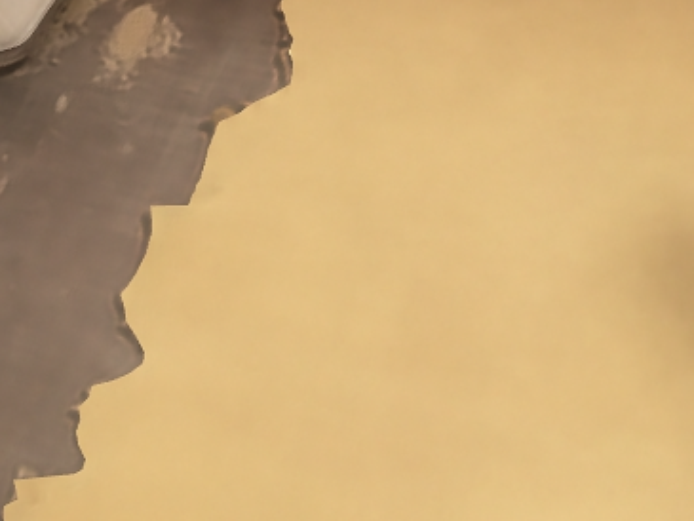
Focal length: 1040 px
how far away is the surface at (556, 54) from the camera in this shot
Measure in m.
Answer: 0.249m
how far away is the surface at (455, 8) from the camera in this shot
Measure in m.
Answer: 0.260m
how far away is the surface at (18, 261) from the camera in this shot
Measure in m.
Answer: 0.257m
